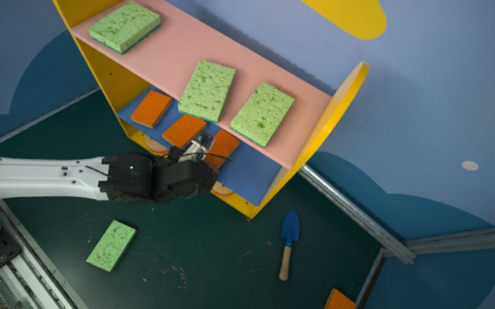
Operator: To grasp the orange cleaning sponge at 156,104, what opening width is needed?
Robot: About 7.2cm.
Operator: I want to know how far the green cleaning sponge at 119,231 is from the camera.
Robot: About 63.7cm.
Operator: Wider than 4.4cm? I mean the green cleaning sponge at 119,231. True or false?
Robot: True.
